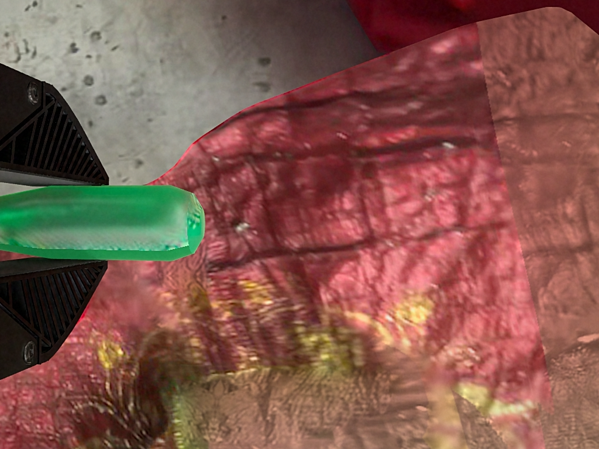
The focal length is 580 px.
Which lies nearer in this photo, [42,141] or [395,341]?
[42,141]

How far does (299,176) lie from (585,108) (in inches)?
5.09

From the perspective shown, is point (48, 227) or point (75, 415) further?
point (75, 415)

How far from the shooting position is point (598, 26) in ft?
0.824

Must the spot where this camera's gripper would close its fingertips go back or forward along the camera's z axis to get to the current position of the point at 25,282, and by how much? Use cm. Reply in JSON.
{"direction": "back", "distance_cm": 4.8}

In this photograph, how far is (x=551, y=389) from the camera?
0.924 feet

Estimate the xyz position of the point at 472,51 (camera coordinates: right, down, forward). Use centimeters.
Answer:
(7.2, -7.2, 24.4)

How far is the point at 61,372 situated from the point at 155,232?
0.141 meters

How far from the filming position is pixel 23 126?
0.142 meters

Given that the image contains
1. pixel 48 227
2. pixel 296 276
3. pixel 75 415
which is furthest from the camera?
pixel 75 415

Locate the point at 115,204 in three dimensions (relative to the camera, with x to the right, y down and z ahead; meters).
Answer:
(-0.057, -0.006, 0.179)

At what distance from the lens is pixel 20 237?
0.181 m

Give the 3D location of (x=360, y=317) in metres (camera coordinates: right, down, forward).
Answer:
(0.028, 0.043, 0.267)

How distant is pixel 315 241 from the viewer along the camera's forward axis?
0.252 meters

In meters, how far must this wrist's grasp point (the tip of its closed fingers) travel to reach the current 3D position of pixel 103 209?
0.023

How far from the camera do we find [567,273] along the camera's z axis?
269 mm

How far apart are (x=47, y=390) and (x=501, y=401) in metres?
0.219

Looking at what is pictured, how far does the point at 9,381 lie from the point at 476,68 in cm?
25.6

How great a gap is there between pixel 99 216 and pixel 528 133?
18.1 cm

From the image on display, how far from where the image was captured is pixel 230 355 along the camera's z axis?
0.274 metres

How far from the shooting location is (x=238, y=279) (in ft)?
0.854

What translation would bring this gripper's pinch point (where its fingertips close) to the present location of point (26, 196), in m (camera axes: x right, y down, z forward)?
(-0.009, -0.008, -0.011)

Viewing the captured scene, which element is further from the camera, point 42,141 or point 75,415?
point 75,415

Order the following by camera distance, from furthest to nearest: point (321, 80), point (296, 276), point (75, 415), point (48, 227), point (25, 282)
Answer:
point (75, 415) → point (296, 276) → point (321, 80) → point (48, 227) → point (25, 282)

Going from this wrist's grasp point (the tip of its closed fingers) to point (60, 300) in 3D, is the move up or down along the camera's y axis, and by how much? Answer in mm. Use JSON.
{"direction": "down", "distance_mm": 22}

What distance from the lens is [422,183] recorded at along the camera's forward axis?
250 mm

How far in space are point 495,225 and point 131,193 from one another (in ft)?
0.528
